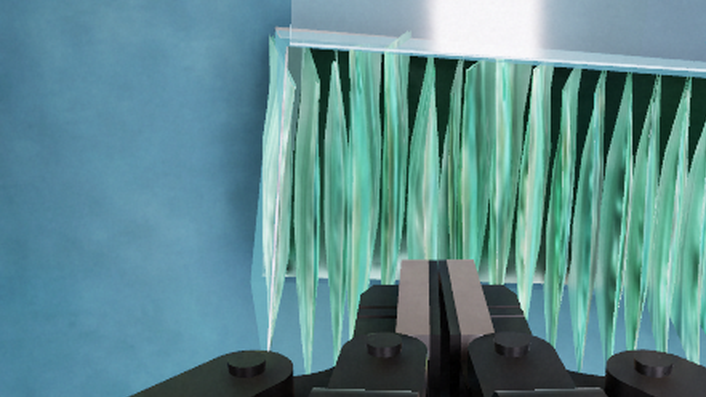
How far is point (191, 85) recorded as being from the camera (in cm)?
30.6

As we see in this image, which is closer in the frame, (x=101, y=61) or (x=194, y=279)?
(x=101, y=61)

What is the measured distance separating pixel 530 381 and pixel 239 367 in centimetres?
3.7

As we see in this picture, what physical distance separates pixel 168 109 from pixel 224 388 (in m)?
0.211

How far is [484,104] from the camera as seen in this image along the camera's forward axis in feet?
0.864

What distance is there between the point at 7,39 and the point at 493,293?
0.698 ft

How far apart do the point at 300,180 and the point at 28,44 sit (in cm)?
11.1

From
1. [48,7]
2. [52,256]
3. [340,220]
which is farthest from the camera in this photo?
[52,256]

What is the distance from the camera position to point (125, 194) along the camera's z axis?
12.33 inches

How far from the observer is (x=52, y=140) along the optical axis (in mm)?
305

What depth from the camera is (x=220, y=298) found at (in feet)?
1.074

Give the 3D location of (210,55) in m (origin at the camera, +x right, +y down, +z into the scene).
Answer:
(-0.049, -0.050, 0.304)

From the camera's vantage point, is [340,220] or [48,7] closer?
[340,220]

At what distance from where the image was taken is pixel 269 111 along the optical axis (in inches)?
10.73

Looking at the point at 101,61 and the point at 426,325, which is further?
the point at 101,61

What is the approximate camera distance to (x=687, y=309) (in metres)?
0.280

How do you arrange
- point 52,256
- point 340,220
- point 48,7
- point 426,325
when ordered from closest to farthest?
point 426,325, point 340,220, point 48,7, point 52,256

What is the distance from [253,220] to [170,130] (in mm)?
44

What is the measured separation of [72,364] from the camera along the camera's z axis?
327 millimetres

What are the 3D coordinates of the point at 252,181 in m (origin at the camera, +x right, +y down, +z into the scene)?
(-0.037, -0.006, 0.317)

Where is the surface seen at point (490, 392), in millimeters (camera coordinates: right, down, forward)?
(17, 24, 106)

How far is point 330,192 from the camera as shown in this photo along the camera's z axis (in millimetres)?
246

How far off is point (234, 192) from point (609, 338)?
142 mm
